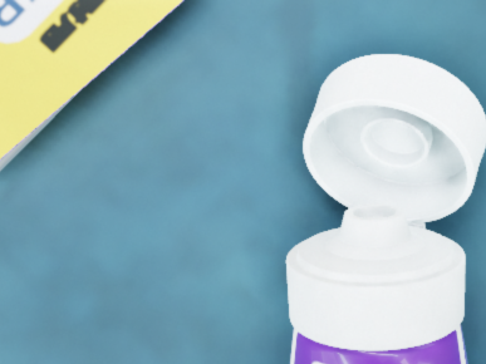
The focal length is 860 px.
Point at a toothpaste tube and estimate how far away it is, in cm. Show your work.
Pixel: (377, 335)
Edges: (287, 296), (464, 302)
Size in the image = sqrt((464 - 287)^2 + (302 - 296)^2) = 177 px
Physical size: about 3.1 cm
Distance = focal length * physical size / size in the image = 860 * 3.1 / 177 = 15.1 cm
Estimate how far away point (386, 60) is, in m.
0.151
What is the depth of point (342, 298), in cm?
14.3
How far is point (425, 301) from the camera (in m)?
0.144
